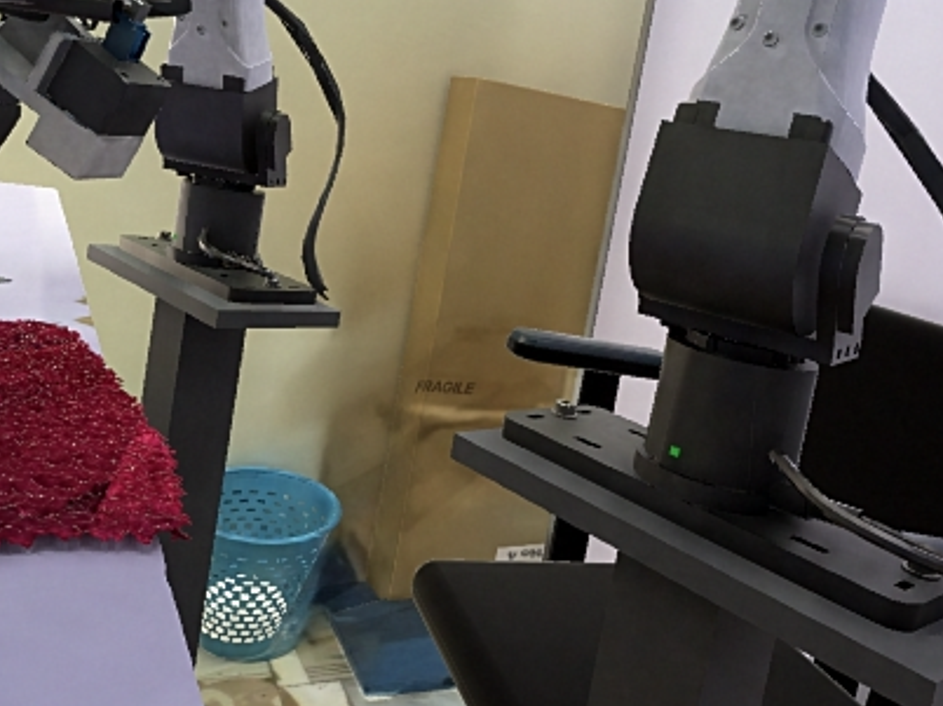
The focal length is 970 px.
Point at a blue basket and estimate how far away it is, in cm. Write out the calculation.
Pixel: (252, 620)
Edge pixels: (258, 653), (286, 471)
Size in the image = sqrt((286 - 258)^2 + (653 - 471)^2) = 184 px
True size: about 34.5 cm
Distance = focal length * true size / size in the image = 970 * 34.5 / 184 = 181.9 cm
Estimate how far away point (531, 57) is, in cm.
221.5
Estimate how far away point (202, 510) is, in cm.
73.6
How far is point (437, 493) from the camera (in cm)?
209.2
